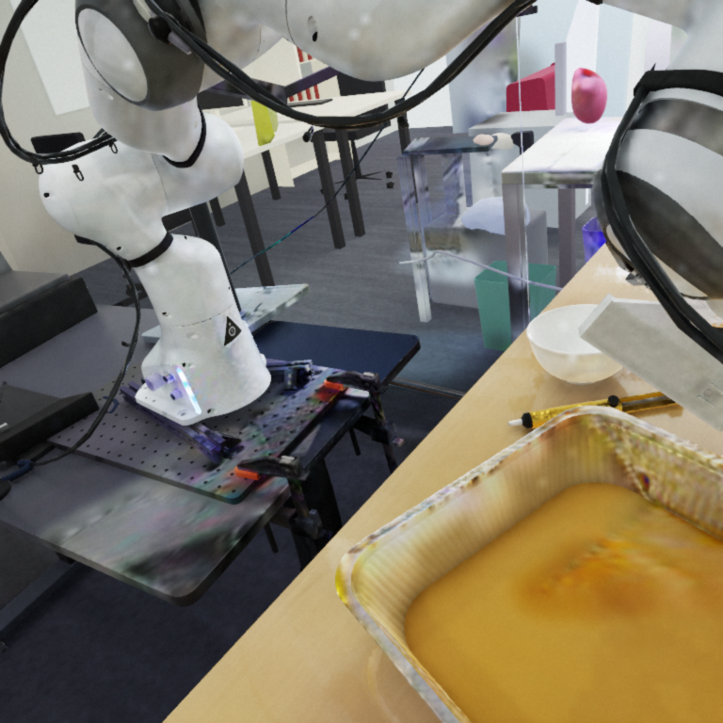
[request] Pixel [380, 503] and pixel [418, 18]: distance? Measure in centimetres.
[reply] Roughly 43.6 cm in a straight line.
[request] i need the depth for pixel [696, 303]
Measure in centimetres.
[reply] Its depth is about 42.7 cm.
[request] Check the photo: how much farther is pixel [380, 503] than pixel [418, 18]? Measure in centimetres.
[reply] Pixel [380, 503] sits 26.3 cm further back.
[request] Compute the depth of pixel [289, 680] in camera coordinates. Measure in centimetres.
[reply] 47.2 cm from the camera.
[request] What's the depth to pixel [284, 435]? Measure in centimetres.
[reply] Roughly 86.4 cm.
[request] Which is closer to the camera if you compare pixel [17, 636] and pixel [323, 514]?
[reply] The nearer one is pixel [323, 514].
